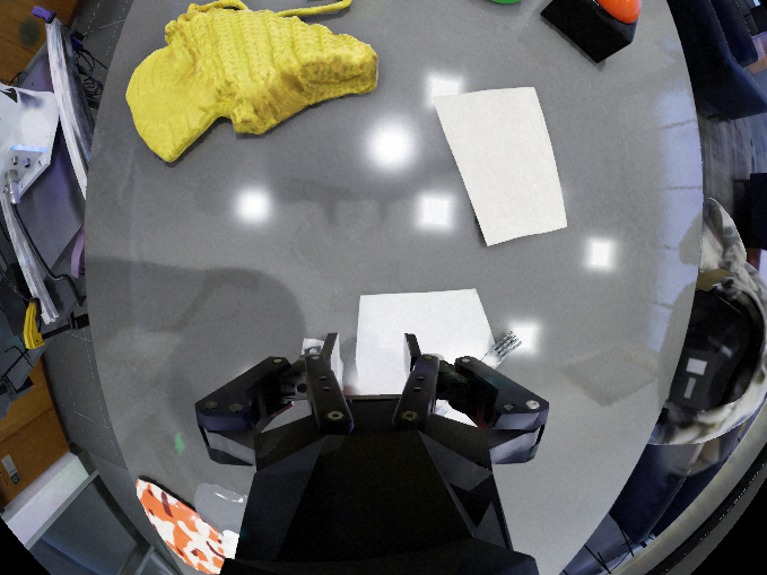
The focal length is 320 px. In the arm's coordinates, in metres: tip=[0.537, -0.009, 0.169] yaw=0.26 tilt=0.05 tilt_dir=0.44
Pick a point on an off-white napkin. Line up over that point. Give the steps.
Off-white napkin: at (494, 165)
Going straight down, the gripper lands at: (365, 302)
Error right in the image: about 0.137 m
Error up in the image: about 0.142 m
Image right, in the arm's axes = (cos(yaw), sin(yaw)) = (cos(0.26), sin(0.26)) = (0.966, 0.257)
Image up, in the arm's axes = (-sin(yaw), cos(yaw)) = (-0.257, 0.966)
Move = error right * image right + error up * image up = 0.137 * (0.966, 0.257) + 0.142 * (-0.257, 0.966) = (0.096, 0.172) m
Goal = tip + move = (0.537, -0.009) + (0.096, 0.172) = (0.633, 0.163) m
Length of the move = sqrt(0.096^2 + 0.172^2) = 0.197 m
Lined up before moving (within 0.02 m)? 0.197 >= 0.02, so no
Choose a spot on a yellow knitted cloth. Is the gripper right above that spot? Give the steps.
Yellow knitted cloth: at (212, 58)
Going straight down, the gripper lands at: (365, 302)
Error right in the image: about -0.152 m
Error up in the image: about 0.248 m
Image right, in the arm's axes = (cos(yaw), sin(yaw)) = (cos(0.26), sin(0.26)) = (0.966, 0.257)
Image up, in the arm's axes = (-sin(yaw), cos(yaw)) = (-0.257, 0.966)
Move = error right * image right + error up * image up = -0.152 * (0.966, 0.257) + 0.248 * (-0.257, 0.966) = (-0.211, 0.201) m
Goal = tip + move = (0.537, -0.009) + (-0.211, 0.201) = (0.326, 0.192) m
Length of the move = sqrt((-0.211)^2 + 0.201^2) = 0.291 m
Lined up (within 0.02 m)? 0.291 >= 0.02, so no
